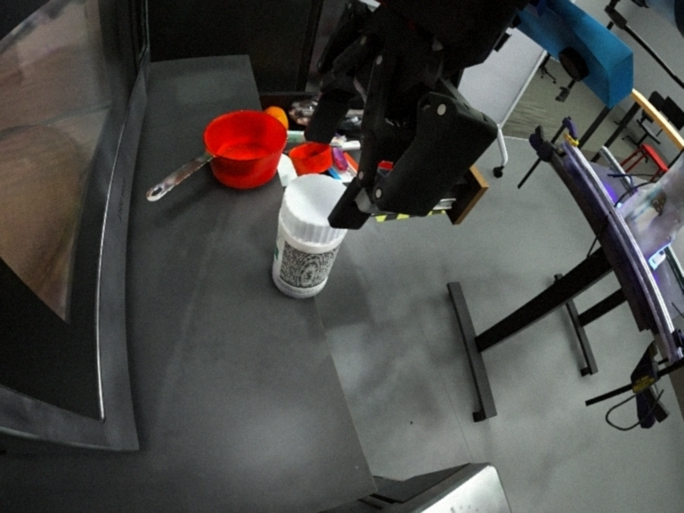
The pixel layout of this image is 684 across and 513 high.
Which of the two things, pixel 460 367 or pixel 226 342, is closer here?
pixel 226 342

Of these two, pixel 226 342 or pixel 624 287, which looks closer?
pixel 226 342

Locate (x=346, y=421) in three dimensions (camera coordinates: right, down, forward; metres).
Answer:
(0.003, 0.137, 0.255)

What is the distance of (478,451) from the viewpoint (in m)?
1.048

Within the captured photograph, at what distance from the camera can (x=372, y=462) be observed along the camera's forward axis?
96.7cm

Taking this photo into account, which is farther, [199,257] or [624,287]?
[624,287]

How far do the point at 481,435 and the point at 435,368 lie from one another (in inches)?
13.33

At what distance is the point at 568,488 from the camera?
3.249ft

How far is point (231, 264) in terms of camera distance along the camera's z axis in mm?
309

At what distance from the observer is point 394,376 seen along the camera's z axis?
45.54 inches

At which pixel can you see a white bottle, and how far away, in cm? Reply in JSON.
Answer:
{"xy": [295, 279], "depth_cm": 27.6}

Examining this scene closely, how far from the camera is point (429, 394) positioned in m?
1.144

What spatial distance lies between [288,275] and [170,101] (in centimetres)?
36.7

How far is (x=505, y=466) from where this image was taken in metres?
1.026

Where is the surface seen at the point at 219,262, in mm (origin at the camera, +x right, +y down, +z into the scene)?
(-118, 6, 308)

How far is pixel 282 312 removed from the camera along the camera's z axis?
0.296 m

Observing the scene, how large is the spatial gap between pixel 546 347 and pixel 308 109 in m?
1.490

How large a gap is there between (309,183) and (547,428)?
1.527 metres

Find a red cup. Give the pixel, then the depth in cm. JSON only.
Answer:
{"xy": [255, 157], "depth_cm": 38.8}
